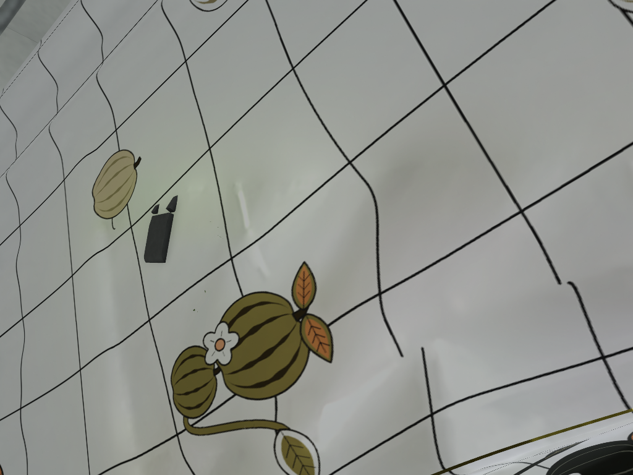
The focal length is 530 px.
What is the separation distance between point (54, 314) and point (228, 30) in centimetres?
39.1

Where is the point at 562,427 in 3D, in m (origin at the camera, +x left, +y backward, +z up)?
(-0.152, -0.325, -0.117)

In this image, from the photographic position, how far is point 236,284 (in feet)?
1.51

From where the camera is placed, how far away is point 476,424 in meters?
0.35

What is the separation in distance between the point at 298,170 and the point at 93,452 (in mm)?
348

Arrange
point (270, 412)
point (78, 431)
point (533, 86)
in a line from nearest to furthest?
point (533, 86) < point (270, 412) < point (78, 431)

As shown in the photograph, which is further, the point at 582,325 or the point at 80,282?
the point at 80,282

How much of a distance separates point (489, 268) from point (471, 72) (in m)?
0.15

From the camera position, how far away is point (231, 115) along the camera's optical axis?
51.9 centimetres

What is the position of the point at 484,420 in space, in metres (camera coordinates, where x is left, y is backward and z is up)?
(-0.113, -0.352, -0.122)

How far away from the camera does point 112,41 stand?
0.69 metres

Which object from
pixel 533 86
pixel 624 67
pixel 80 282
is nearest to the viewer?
pixel 624 67

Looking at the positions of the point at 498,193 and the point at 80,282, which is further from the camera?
the point at 80,282

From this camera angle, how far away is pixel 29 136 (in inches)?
31.02

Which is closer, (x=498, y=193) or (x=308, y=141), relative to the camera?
(x=498, y=193)

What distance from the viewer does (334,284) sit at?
1.375 feet

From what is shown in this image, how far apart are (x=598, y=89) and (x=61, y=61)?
71.1 centimetres

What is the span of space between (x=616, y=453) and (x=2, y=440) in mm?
658

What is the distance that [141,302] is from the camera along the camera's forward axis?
0.53m

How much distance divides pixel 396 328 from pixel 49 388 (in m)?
0.43

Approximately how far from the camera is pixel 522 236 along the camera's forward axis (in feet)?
1.20

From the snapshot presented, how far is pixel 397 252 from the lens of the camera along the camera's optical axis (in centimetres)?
40.7

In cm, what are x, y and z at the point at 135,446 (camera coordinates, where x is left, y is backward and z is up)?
(17.0, -49.5, -19.6)
